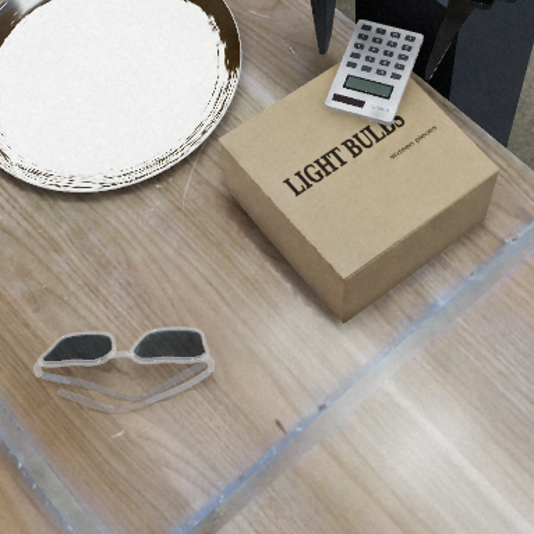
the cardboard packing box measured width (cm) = 17.0
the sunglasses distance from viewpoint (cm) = 73.8
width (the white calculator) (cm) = 5.5
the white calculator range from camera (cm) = 73.2
